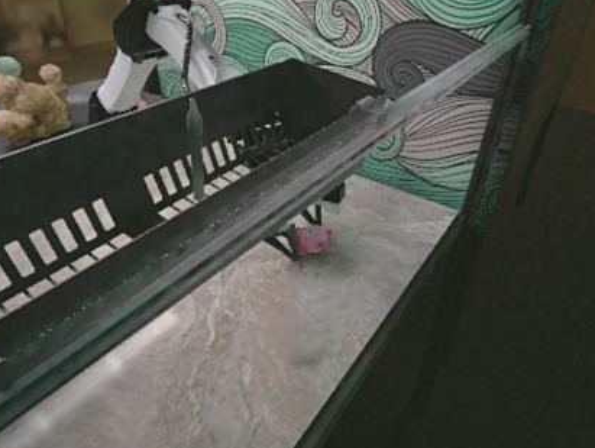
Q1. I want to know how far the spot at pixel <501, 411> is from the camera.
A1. Looks like 135.5 cm.

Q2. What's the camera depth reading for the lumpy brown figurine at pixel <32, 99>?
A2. 104.7 cm, roughly.

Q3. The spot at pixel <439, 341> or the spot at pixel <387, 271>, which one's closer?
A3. The spot at pixel <387, 271>, by the look of it.

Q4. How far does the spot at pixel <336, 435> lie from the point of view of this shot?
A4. Its depth is about 131.9 cm.

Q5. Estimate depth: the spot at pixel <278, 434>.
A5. Its depth is about 53.9 cm.

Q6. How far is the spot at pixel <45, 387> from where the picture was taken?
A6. The camera is 17.2 cm from the spot at pixel <45, 387>.

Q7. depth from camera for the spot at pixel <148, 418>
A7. Looks like 56.1 cm.

